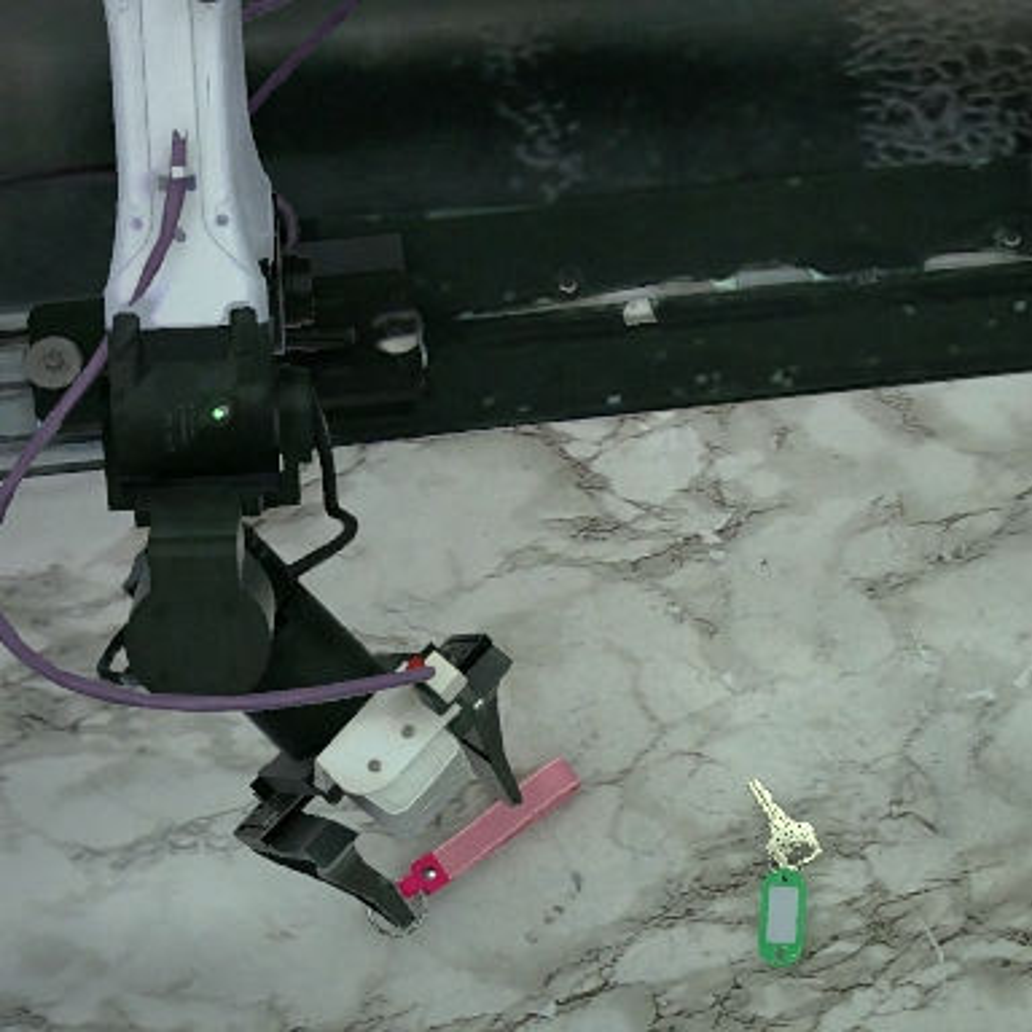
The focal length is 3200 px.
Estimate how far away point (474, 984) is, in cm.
156.8
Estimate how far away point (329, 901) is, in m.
1.58
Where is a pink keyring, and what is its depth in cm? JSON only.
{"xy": [554, 788], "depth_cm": 158.9}
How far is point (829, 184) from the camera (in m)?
1.75
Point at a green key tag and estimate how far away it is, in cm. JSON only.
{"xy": [772, 936], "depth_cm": 158.4}
